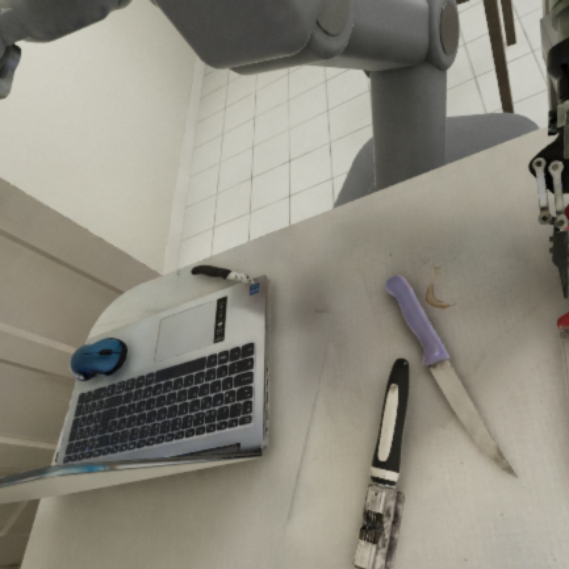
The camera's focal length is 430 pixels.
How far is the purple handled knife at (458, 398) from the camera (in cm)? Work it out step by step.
Actual span ~ 21.8 cm
Edges: (390, 277), (497, 466)
Apparent span = sqrt((497 - 390)**2 + (466 - 277)**2) = 217 px
Distance from the camera = focal length * actual span / apparent span = 430 * 21.8 / 217 = 43.2 cm
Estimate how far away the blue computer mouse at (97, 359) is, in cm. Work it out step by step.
Actual span ~ 8.9 cm
Edges: (69, 368), (127, 351)
Apparent span = sqrt((127 - 69)**2 + (368 - 351)**2) = 60 px
Distance from the camera = focal length * actual span / apparent span = 430 * 8.9 / 60 = 63.8 cm
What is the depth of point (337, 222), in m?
0.583
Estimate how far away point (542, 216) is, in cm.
36.8
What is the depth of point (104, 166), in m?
1.737
